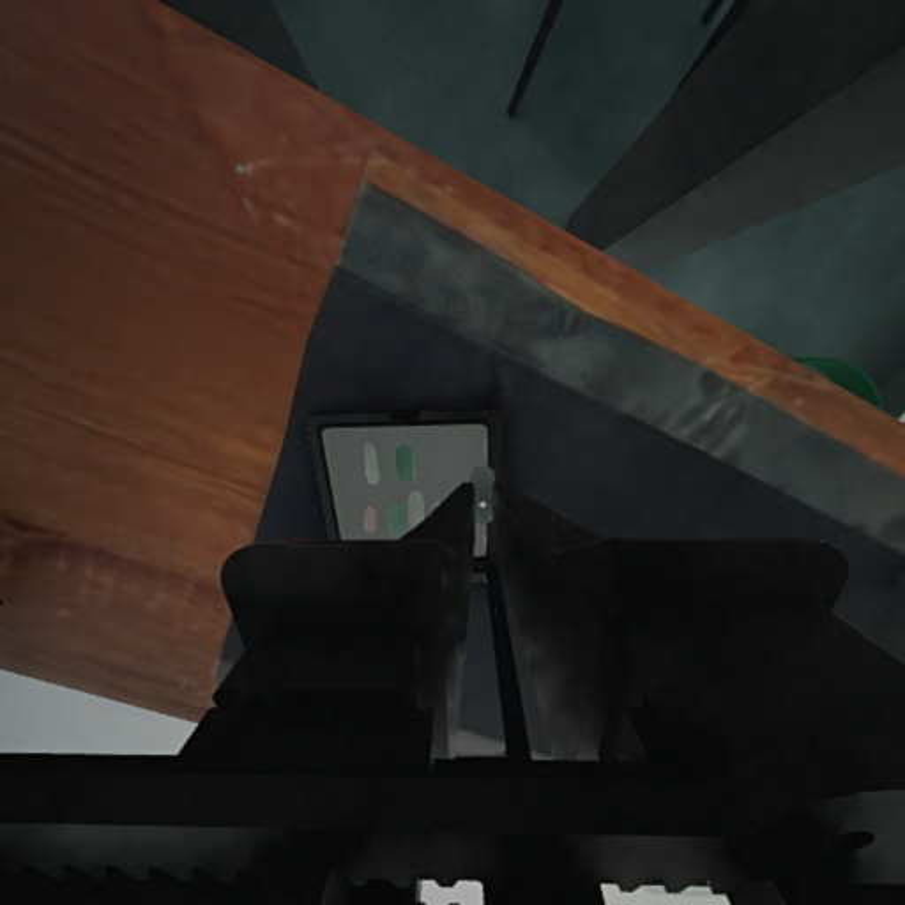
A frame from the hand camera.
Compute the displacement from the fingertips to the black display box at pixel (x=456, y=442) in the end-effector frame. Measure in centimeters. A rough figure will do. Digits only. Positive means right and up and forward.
(-1, 1, 3)

